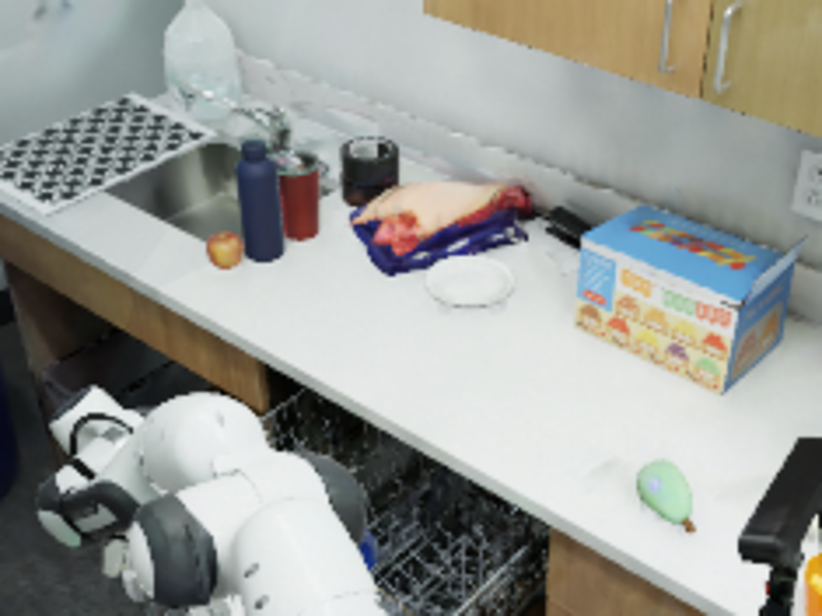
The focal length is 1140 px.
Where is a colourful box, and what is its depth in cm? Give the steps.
Location: (704, 281)
Opposite edges: (577, 281), (783, 319)
Apparent size = √((783 - 577)² + (319 - 281)²) = 209 px
Real size ≈ 32.8 cm
Depth = focal length × real size / apparent size = 1140 × 32.8 / 209 = 178.9 cm
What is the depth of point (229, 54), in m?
2.457
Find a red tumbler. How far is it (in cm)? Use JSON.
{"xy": [306, 218], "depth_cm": 205.9}
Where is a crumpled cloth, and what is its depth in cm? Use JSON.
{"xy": [442, 197], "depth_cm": 207.9}
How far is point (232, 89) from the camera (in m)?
2.495
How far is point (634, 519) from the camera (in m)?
1.520
